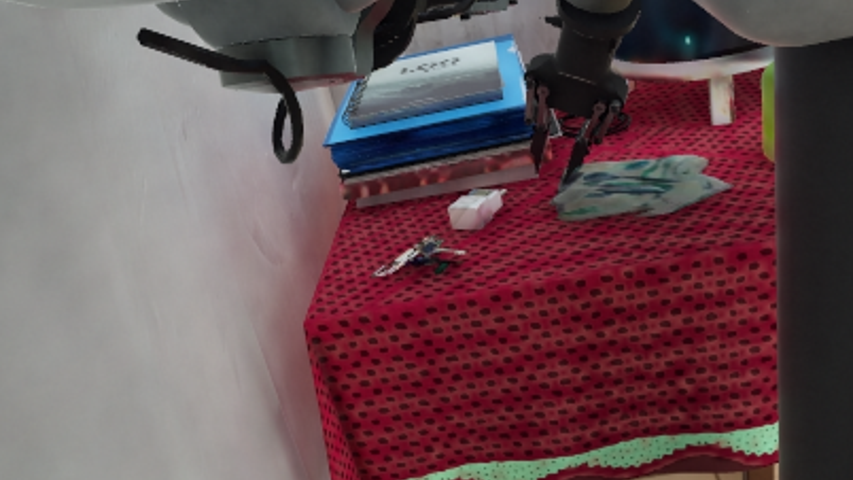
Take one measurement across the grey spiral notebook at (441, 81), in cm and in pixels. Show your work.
Real size ~ 17.2 cm
Opposite edges: (348, 100), (498, 70)
Size in pixels = sqrt((498 - 348)**2 + (100 - 70)**2) = 153 px
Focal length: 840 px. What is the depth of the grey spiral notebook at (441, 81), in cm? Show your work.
Distance = focal length * real size / size in pixels = 840 * 17.2 / 153 = 94.4 cm
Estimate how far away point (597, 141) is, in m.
0.77
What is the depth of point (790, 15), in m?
0.26
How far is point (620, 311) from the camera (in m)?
0.71
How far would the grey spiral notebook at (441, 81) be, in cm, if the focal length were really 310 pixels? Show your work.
Distance = focal length * real size / size in pixels = 310 * 17.2 / 153 = 34.8 cm
